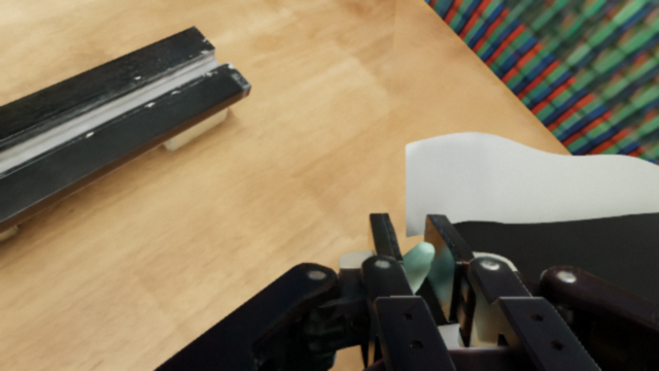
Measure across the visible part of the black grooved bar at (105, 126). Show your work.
True size ≈ 7.0 cm
Edges: (78, 74), (125, 163)
Apparent size = √((125 − 78)² + (163 − 74)²) = 101 px
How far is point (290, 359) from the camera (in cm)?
12.1
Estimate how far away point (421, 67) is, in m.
0.505
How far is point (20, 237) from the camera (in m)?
0.303
